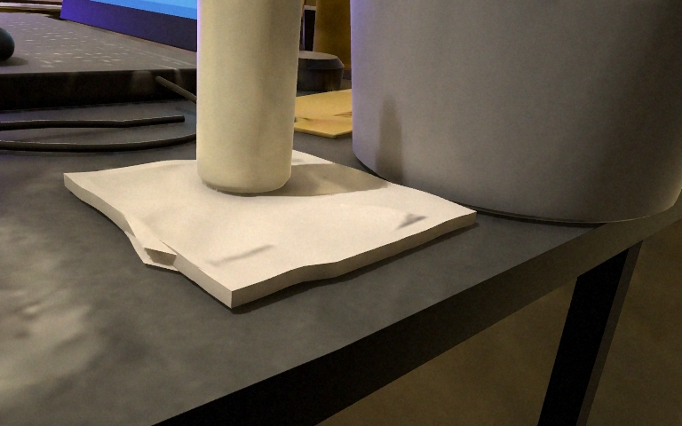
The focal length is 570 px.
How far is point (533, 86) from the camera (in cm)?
20.1
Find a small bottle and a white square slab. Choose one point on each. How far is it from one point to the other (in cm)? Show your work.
Small bottle: at (238, 37), depth ≈ 18.6 cm
White square slab: at (309, 229), depth ≈ 18.4 cm
Offset in the image plane ≈ 6.7 cm
Depth offset = 18.6 − 18.4 = 0.2 cm
Straight-line distance = √(offset in the image plane² + depth offset²) = √(6.7² + 0.2²) = 6.7 cm
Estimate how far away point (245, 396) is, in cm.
12.1
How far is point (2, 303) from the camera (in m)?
0.14
